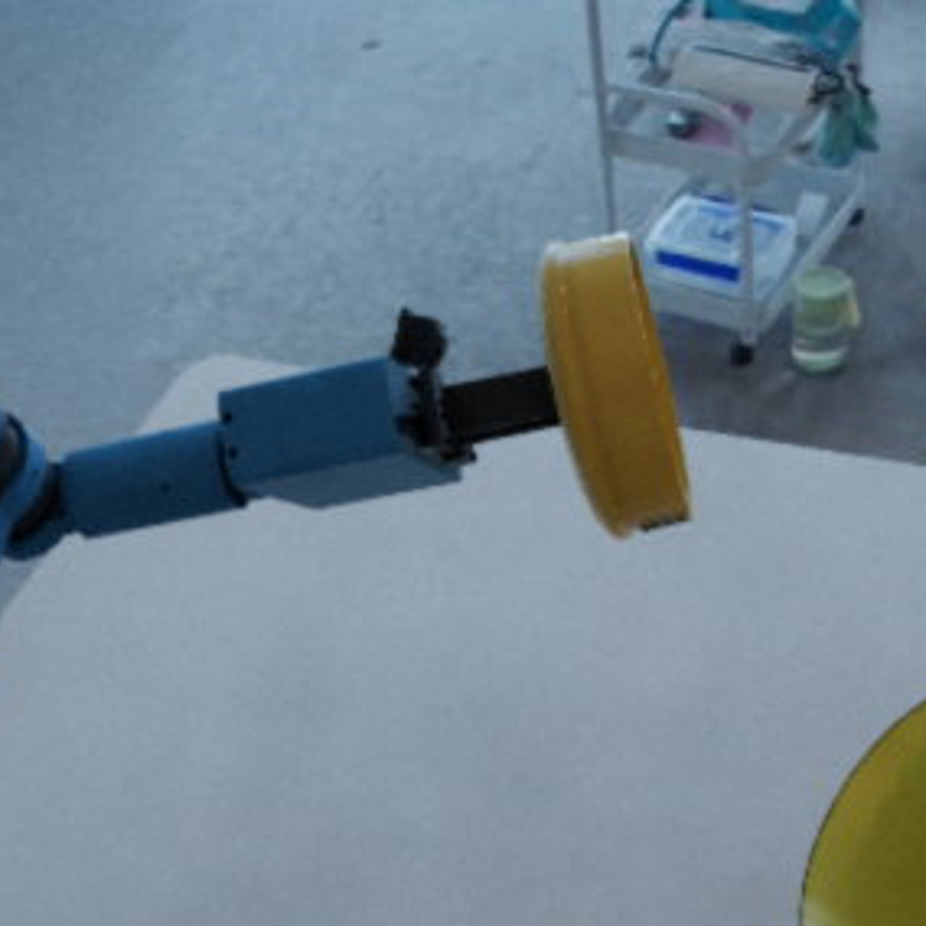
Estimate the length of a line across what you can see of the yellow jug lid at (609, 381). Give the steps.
Physical size ~ 13.6 cm
Edge pixels: (575, 244), (647, 531)
Apparent size = sqrt((647 - 575)**2 + (531 - 244)**2) = 296 px
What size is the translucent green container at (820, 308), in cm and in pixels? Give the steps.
Physical size ~ 15.3 cm
Edge pixels: (824, 267), (824, 368)
Apparent size = 368 - 267 = 101 px
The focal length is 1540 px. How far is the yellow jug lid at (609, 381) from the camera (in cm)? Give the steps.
Distance = focal length * physical size / apparent size = 1540 * 13.6 / 296 = 70.8 cm
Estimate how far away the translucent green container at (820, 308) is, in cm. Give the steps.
Distance = focal length * physical size / apparent size = 1540 * 15.3 / 101 = 233.3 cm
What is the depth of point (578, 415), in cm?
67.2
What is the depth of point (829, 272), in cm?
229.4
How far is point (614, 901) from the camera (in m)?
0.979
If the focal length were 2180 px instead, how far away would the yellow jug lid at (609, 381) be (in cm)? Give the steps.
Distance = focal length * physical size / apparent size = 2180 * 13.6 / 296 = 100.2 cm
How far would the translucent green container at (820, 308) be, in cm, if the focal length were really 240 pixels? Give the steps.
Distance = focal length * physical size / apparent size = 240 * 15.3 / 101 = 36.4 cm
